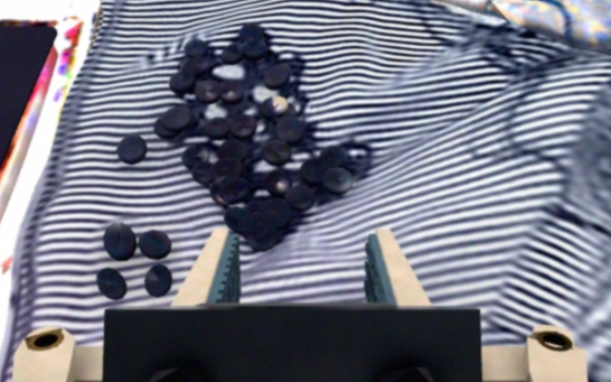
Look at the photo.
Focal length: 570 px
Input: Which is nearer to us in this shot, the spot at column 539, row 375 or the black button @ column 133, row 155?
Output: spot at column 539, row 375
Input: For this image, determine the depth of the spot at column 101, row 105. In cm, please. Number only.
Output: 30.6
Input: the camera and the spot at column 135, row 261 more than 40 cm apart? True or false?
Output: false
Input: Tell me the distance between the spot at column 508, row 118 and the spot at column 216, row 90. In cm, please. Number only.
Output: 14.5
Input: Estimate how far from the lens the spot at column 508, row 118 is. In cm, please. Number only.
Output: 26.3
